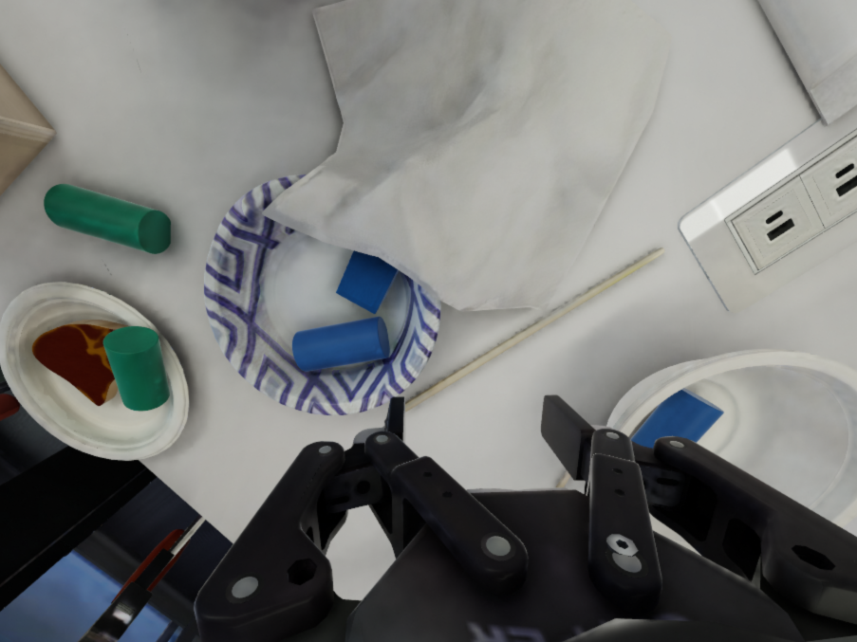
Needed: the hand-frame displacement taking the fingertips to the thin draped sheet at <484, 91>.
1.0 centimeters right / 15.8 centimeters up / 5.2 centimeters forward
The green cylinder at <131, 228> sits on which side of the fingers, left or right?
Left
L/R offset to the blue cylinder at <310, 346> from the tips?
9.7 centimeters left
How far ahead of the fingertips, along the gripper's axis, is the green cylinder at <131, 228>?
7.0 centimeters
